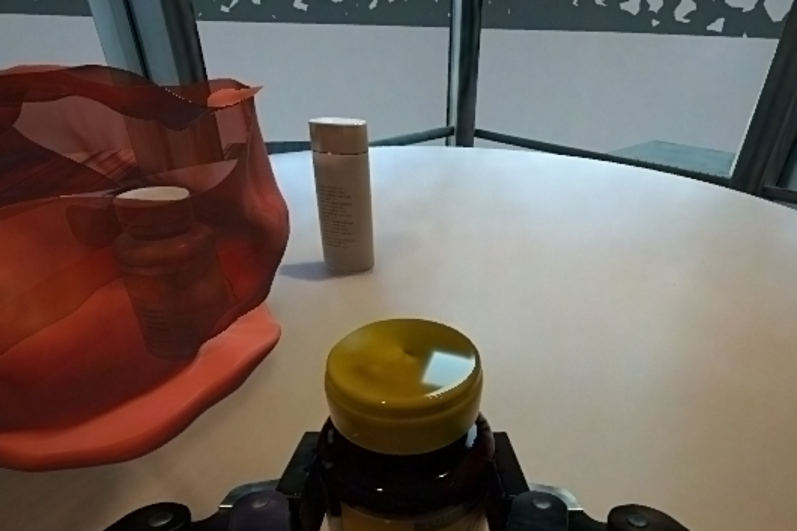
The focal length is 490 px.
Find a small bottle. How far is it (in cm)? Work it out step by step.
Position in the image: (348, 224)
Edge pixels: (340, 153), (347, 271)
Size in the image = sqrt((347 - 340)**2 + (271 - 153)**2) = 118 px
Actual size ~ 9.6 cm
Depth = focal length * actual size / size in the image = 490 * 9.6 / 118 = 39.9 cm
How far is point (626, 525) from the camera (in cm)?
9.8
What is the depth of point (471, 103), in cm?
155.5
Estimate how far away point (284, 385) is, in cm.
28.9
